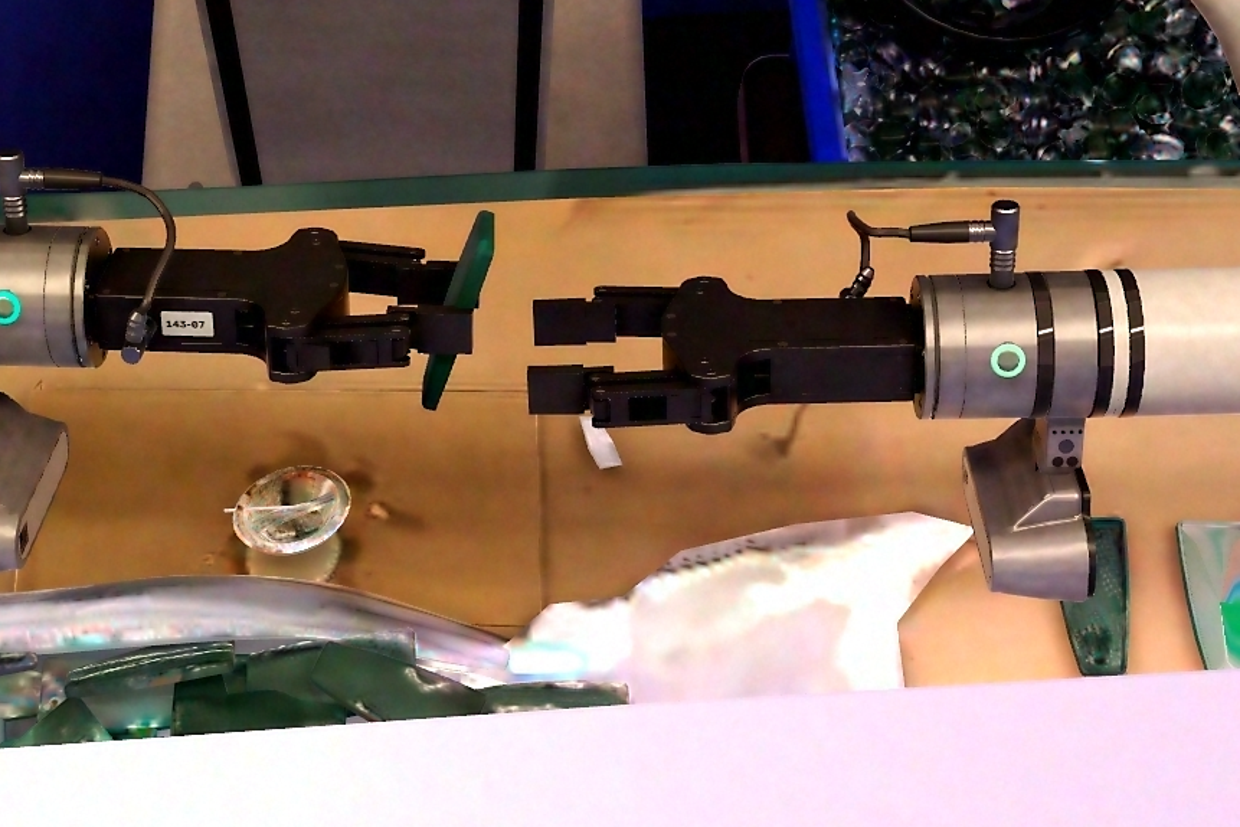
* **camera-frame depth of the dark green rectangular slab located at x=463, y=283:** 877 millimetres
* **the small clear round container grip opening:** 57 millimetres
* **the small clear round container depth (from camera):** 1111 millimetres
